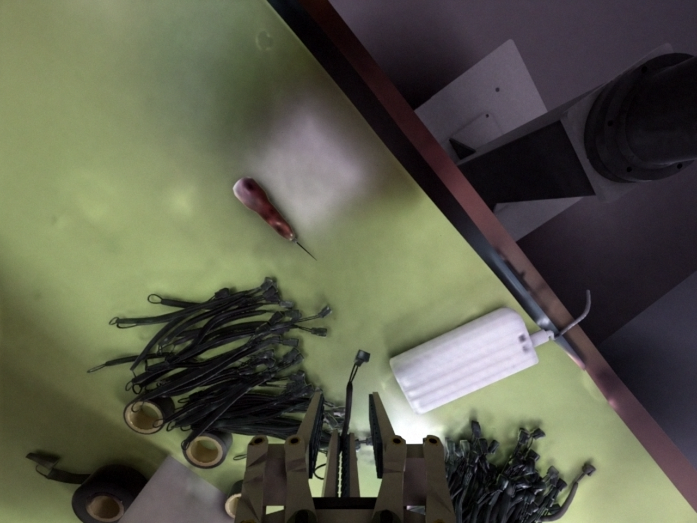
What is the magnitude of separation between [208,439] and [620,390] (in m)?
0.521

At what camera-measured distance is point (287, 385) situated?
279 millimetres

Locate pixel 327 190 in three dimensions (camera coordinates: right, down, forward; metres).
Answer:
(-0.022, -0.075, 0.250)

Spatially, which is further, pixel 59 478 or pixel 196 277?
pixel 59 478

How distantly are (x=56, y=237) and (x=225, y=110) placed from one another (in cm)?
23.0

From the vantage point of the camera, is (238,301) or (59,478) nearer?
(238,301)

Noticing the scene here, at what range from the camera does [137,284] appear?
0.266 meters

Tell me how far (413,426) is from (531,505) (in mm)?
180

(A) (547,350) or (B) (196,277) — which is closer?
(B) (196,277)

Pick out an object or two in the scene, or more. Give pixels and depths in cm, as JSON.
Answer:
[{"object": "cord", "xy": [362, 354], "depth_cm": 16.6}, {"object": "white power bank", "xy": [438, 371], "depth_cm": 25.9}, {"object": "tape roll", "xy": [106, 497], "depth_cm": 31.6}]

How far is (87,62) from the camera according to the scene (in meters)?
0.225

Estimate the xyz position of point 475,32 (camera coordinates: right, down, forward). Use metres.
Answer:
(0.474, -0.852, 0.883)

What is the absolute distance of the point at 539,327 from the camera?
0.931 ft

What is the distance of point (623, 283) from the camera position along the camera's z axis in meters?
1.078

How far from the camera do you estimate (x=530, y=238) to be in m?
1.033

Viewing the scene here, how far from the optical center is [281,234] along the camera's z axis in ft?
0.802

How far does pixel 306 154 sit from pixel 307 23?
0.116 metres

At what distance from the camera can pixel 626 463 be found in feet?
1.065
